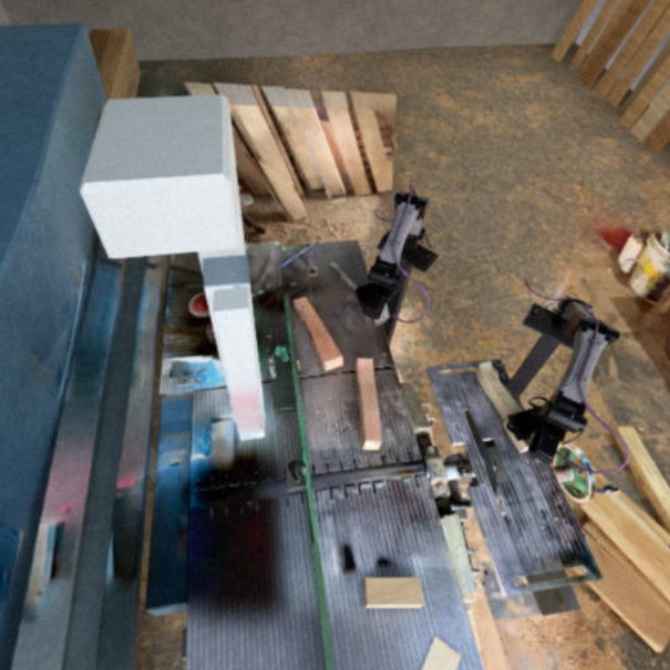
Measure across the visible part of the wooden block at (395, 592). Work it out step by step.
Real span ~ 12.8 cm
Endpoints: (364, 592), (421, 592)
Span in pixels = 421 - 364 = 57 px
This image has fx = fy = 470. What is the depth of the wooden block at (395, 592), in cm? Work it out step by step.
Depth = focal length * real span / span in pixels = 470 * 12.8 / 57 = 105.5 cm
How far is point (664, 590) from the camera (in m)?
1.818
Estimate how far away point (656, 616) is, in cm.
179.6
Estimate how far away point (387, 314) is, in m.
1.459
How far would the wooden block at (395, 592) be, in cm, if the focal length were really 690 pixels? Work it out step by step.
Depth = focal length * real span / span in pixels = 690 * 12.8 / 57 = 154.9 cm
